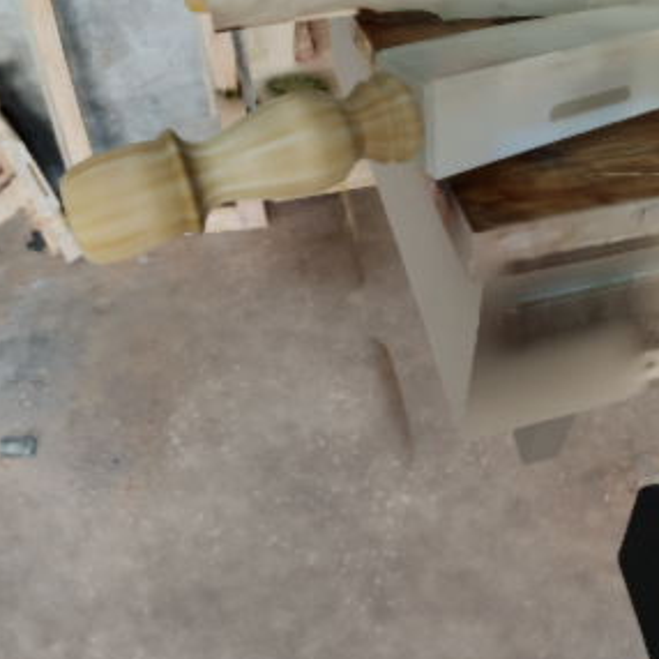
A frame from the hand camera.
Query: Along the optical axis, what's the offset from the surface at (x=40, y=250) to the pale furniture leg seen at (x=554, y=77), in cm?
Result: -129.1 cm
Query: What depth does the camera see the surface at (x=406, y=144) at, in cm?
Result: 32.5 cm
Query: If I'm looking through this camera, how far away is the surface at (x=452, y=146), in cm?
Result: 33.2 cm
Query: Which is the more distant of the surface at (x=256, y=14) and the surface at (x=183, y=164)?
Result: the surface at (x=256, y=14)
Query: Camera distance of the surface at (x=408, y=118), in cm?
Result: 31.4 cm
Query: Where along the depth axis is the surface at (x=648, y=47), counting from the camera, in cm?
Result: 34.5 cm
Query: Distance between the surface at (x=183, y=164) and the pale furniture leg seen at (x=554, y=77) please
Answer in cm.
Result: 23.7 cm
